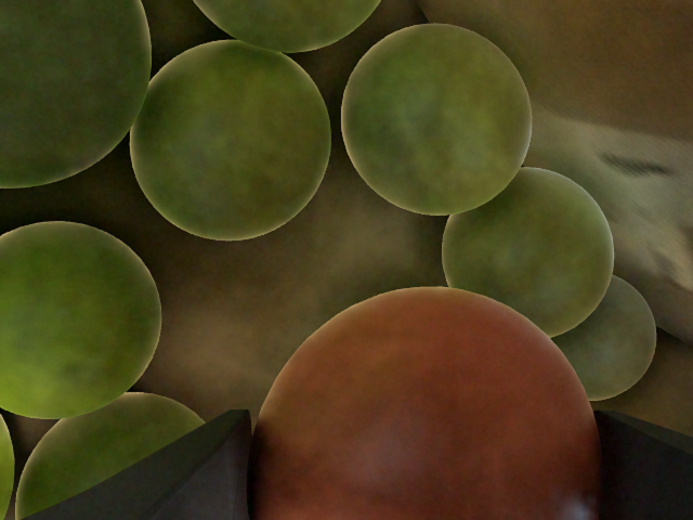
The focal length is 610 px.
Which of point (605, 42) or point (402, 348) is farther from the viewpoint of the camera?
point (605, 42)

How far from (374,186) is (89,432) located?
0.067 m

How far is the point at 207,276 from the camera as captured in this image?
0.128 metres

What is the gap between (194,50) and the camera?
0.307ft

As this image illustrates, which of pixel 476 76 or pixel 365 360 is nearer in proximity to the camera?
pixel 365 360

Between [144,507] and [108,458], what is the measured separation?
69mm

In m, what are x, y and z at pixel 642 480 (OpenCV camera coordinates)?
(0.032, 0.024, 0.066)

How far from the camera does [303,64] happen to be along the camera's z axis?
0.117 m

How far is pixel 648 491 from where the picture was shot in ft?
0.211

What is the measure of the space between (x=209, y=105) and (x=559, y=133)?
7.4 cm

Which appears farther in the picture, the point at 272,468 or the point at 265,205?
the point at 265,205

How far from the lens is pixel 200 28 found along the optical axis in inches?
4.24

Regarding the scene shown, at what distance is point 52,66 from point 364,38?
66 millimetres

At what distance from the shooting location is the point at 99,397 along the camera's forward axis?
9.6cm

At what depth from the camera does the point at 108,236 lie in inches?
3.99

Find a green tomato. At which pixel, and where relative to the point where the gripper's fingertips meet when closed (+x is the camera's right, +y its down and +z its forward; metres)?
(414,114), offset (0.001, -0.049, 0.016)

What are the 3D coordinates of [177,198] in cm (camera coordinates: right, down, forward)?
(-2.5, -0.9, 9.1)

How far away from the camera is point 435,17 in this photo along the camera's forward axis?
12.0 centimetres
